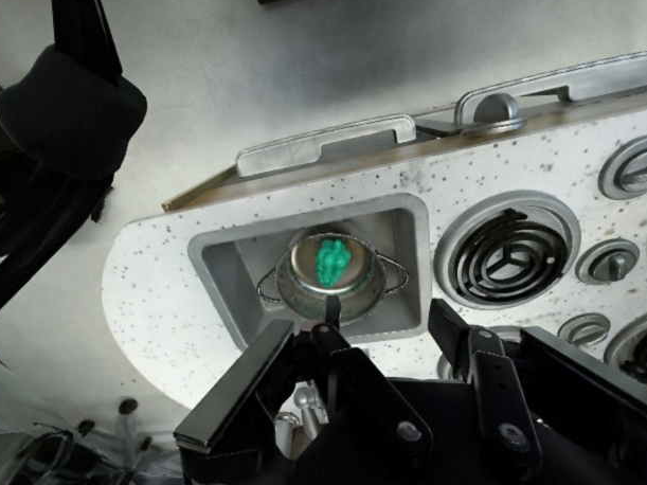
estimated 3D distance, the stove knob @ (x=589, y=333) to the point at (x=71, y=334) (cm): 168.6
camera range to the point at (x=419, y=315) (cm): 31.3
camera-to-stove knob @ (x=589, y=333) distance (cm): 30.1
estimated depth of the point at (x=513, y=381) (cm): 8.0
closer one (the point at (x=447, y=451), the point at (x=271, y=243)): point at (x=447, y=451)
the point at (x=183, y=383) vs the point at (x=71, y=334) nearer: point at (x=183, y=383)
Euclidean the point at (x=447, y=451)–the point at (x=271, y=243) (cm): 31.3
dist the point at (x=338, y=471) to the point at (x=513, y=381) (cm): 5.9
